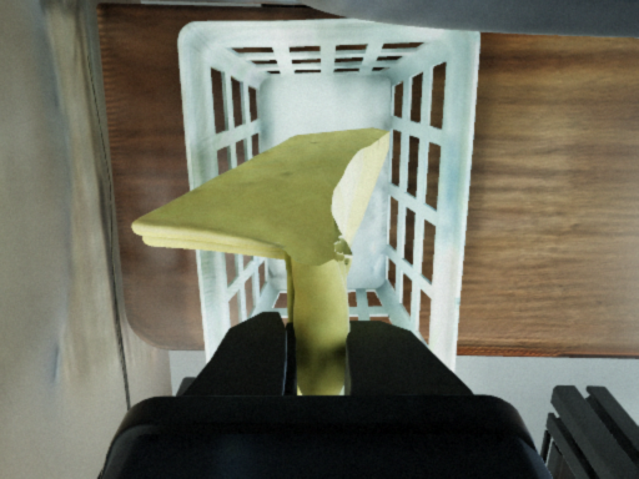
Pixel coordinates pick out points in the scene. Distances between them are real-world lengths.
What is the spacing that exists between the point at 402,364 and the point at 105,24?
0.218 meters

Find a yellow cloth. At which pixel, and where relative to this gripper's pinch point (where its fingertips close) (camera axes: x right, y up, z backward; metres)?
(321, 196), offset (0.000, 0.033, -0.015)

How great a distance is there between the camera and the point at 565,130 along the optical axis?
249mm

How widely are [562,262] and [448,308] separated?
0.302 feet

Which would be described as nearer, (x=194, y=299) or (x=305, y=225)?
(x=305, y=225)

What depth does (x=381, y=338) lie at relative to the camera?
9.4cm

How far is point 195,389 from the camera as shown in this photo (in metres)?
0.075

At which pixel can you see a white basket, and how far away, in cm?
(287, 101), 24.3 cm

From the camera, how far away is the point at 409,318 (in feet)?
0.809

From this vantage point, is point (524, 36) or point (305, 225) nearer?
point (305, 225)

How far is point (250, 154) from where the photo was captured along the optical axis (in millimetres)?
235

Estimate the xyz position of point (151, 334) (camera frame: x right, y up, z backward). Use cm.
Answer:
(-9.0, -5.1, -28.6)

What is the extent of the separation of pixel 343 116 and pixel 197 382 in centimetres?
18.8

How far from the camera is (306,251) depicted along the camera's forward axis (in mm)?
98

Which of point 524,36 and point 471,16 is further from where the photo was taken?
point 524,36

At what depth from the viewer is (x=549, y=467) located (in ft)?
1.309

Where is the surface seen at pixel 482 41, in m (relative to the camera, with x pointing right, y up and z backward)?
(0.072, 0.087, -0.237)

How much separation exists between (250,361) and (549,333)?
244 mm

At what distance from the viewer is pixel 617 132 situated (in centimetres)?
25.0
